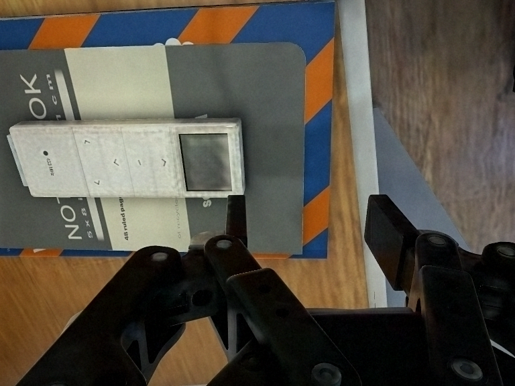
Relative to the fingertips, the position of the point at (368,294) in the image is lower.
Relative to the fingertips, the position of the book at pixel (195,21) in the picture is higher.
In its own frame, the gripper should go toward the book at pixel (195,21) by 5 cm left and 7 cm up.
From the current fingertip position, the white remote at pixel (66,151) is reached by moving 12 cm left, 1 cm up and 7 cm forward.
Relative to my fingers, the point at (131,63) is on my left.
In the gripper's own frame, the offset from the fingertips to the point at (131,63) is 8 cm left, 5 cm up and 8 cm forward.
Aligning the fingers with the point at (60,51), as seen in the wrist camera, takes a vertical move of 6 cm up.
